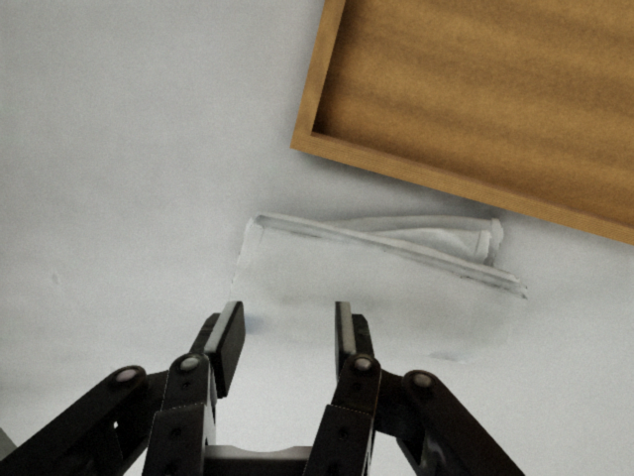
In the left-right direction, the wooden tray wall at x=440, y=177 is displaced from the claw by seven centimetres right.
The depth at the wooden tray wall at x=440, y=177 is seventeen centimetres.
Seen from the wrist camera, the wooden tray wall at x=440, y=177 sits off the gripper axis vertically, at six centimetres up.
The up/down move of the end effector in its own frame that lines it up with the white folded towel at x=278, y=278 is one centimetre up.
The gap from the gripper tips to the spot at pixel x=327, y=157 is around eight centimetres.
The gap between the jaw tips and the spot at pixel x=280, y=223 is about four centimetres.
I need to move sideways to line up with the spot at pixel x=276, y=394, and the move is two centimetres left.
Looking through the camera, the white folded towel at x=278, y=278 is about eighteen centimetres away.
